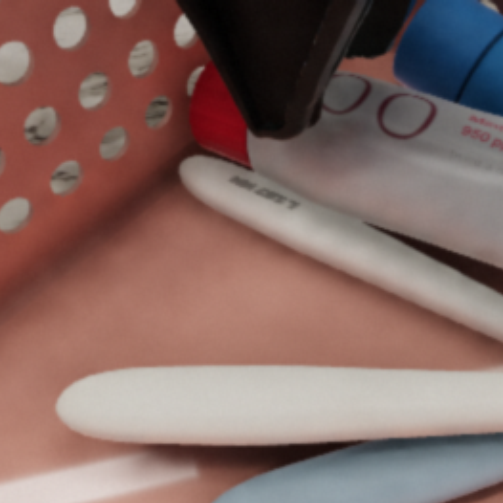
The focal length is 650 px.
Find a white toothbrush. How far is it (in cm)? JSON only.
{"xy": [446, 404], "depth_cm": 11.6}
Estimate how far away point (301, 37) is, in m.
0.120
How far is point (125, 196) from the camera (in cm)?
17.6
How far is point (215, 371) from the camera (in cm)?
12.2
